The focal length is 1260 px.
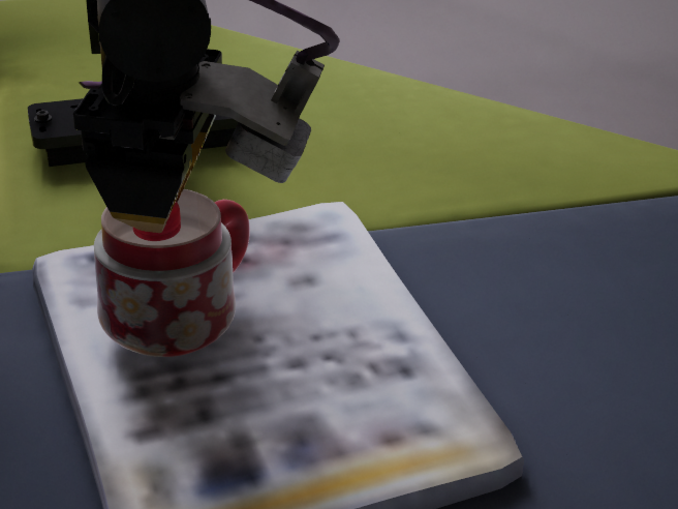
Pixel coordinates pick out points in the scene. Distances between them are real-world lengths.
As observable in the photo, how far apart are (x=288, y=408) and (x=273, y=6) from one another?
27.4 cm

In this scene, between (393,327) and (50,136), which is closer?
(393,327)

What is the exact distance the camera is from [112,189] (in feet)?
2.50

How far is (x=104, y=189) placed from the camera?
0.76 meters

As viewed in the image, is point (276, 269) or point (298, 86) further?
point (276, 269)

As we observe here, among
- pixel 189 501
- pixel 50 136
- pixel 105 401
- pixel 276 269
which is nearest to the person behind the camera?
pixel 189 501

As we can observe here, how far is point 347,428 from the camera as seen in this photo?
782mm

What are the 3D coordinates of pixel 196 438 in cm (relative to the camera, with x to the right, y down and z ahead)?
(-8.7, 11.3, 77.2)

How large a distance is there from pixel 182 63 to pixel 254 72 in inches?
4.89

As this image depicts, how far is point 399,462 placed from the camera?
29.73 inches

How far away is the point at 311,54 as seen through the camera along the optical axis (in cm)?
74.7

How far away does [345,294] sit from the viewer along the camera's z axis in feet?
2.97

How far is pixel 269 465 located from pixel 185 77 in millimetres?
236

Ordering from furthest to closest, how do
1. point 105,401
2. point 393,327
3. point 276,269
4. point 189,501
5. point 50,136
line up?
point 50,136 > point 276,269 > point 393,327 > point 105,401 > point 189,501

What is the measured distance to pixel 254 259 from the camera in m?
0.94

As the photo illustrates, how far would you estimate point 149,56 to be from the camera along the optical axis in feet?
2.12

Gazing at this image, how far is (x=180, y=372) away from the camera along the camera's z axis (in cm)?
82.6

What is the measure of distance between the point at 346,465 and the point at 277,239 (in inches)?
10.19

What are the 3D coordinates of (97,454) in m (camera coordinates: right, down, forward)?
(-0.145, 0.120, 0.755)

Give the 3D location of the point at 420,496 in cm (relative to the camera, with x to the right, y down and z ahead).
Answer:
(4.8, 14.2, 73.6)

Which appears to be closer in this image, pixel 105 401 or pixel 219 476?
pixel 219 476

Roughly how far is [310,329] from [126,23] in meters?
0.30

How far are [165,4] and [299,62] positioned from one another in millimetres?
140
